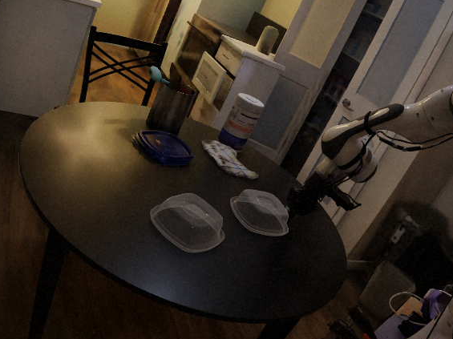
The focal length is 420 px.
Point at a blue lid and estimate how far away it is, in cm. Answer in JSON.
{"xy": [170, 150], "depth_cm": 132.7}
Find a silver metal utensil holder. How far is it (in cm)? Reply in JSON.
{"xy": [171, 112], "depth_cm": 142.3}
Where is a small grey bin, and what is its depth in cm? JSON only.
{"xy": [383, 285], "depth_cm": 235.4}
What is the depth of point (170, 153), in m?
1.307
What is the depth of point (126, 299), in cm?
181.0
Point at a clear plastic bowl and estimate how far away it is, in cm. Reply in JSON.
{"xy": [259, 209], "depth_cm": 115.5}
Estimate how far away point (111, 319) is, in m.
1.682
